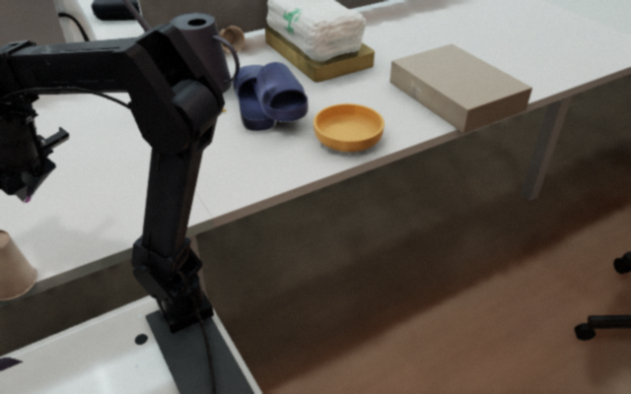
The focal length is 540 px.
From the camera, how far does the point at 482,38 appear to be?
5.305 feet

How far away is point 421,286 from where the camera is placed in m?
1.849

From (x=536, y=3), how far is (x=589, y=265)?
36.62 inches

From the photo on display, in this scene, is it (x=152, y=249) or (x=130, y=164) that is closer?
(x=152, y=249)

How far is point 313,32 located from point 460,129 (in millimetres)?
437

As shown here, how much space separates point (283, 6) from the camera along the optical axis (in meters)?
1.435

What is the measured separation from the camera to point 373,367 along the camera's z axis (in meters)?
1.606

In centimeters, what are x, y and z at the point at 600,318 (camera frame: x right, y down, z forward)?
(85.5, 36.5, 162.4)

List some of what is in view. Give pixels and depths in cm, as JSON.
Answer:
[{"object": "slipper", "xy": [284, 102], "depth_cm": 122.3}, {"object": "bowl", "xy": [334, 124], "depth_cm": 123.8}, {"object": "carton", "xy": [480, 99], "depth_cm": 121.4}]

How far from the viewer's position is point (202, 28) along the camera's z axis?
4.118 feet

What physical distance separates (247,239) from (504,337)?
94.6 cm

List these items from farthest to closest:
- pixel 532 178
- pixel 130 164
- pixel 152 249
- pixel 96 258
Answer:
pixel 532 178 > pixel 130 164 > pixel 96 258 > pixel 152 249

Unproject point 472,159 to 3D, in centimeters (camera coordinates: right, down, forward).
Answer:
(70.1, -16.9, 241.7)

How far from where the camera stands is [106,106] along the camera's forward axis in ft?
4.311

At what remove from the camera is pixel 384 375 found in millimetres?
1586

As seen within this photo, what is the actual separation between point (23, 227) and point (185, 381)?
47.5cm

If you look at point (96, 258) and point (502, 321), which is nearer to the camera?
point (96, 258)

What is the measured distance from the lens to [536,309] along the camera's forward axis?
1.771 metres
